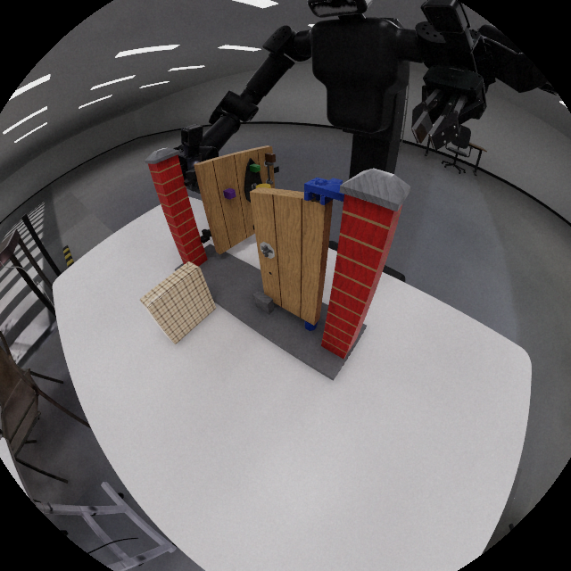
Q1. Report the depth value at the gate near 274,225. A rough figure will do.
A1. That's 25 cm.

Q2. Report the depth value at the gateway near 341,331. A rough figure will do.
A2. That's 28 cm.

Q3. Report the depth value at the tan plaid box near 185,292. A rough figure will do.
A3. That's 32 cm.

